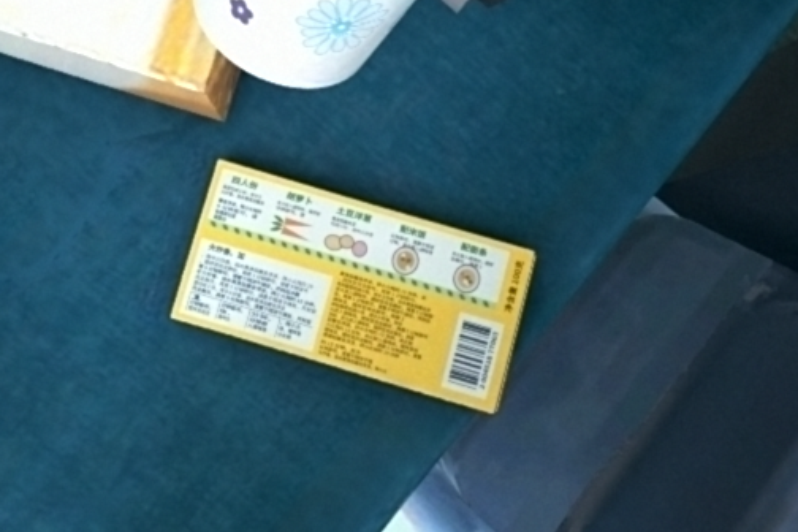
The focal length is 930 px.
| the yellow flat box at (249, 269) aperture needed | 75 mm |
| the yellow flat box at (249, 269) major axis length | 153 mm |
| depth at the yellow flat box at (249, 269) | 425 mm |
